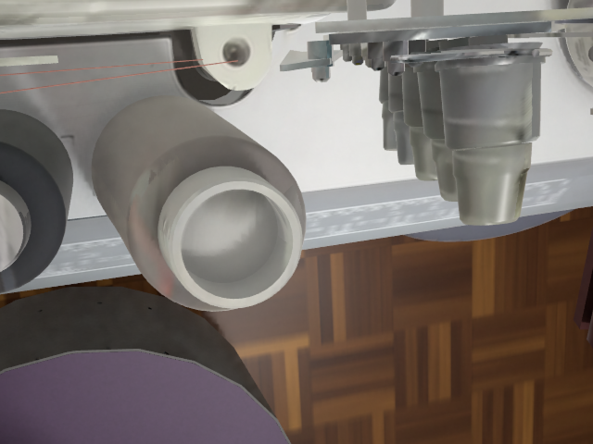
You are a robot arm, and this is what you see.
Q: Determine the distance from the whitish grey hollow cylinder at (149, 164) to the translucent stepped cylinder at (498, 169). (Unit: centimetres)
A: Roughly 12.4 cm
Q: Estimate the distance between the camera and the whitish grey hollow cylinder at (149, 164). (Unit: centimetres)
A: Roughly 24.4 cm
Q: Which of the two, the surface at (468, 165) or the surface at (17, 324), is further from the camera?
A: The surface at (17, 324)
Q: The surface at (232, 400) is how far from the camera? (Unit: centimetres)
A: Roughly 91.4 cm
